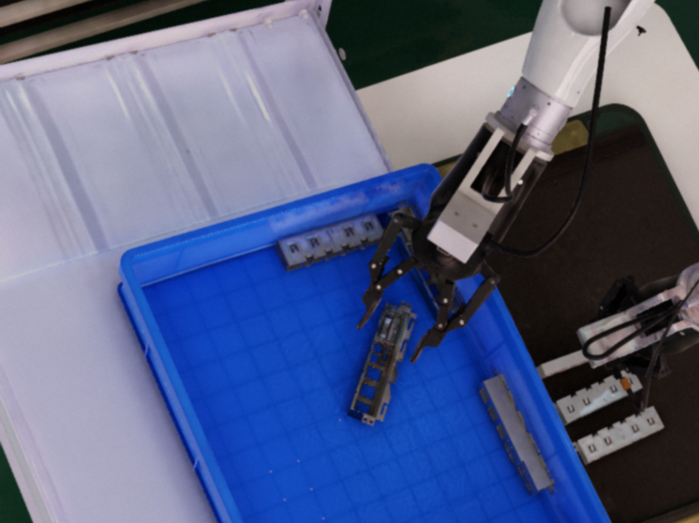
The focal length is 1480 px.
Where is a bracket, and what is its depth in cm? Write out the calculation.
Pixel: (512, 427)
Edges: (488, 380), (541, 491)
Span in pixels = sqrt((541 - 488)**2 + (491 - 380)**2) = 123 px
Physical span ~ 12.6 cm
Depth = focal length * physical span / span in pixels = 1480 * 12.6 / 123 = 151.6 cm
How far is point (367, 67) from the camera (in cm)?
272.8
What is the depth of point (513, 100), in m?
1.401
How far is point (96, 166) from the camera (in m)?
1.484
